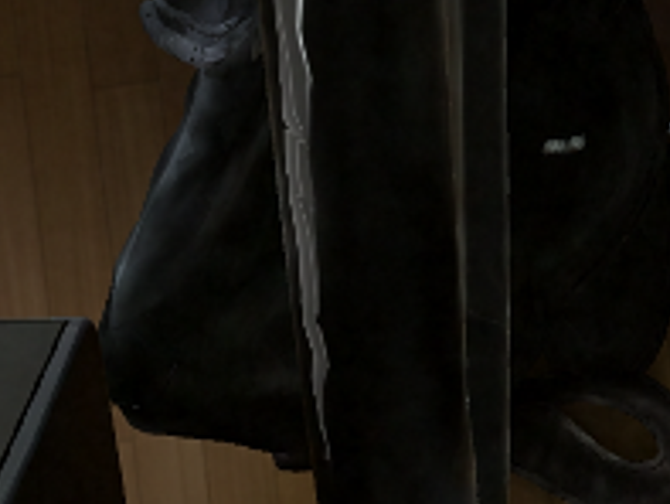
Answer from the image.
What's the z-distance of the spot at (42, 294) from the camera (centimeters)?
Roughly 156.8 cm
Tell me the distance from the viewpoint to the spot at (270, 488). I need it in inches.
Roughly 61.0 in
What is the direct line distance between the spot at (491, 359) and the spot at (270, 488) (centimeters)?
Roughly 145.4 cm
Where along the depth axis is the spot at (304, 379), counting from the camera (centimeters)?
Roughly 7.4 cm
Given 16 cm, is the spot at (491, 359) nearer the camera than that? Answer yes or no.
Yes
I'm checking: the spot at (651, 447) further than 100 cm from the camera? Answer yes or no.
Yes
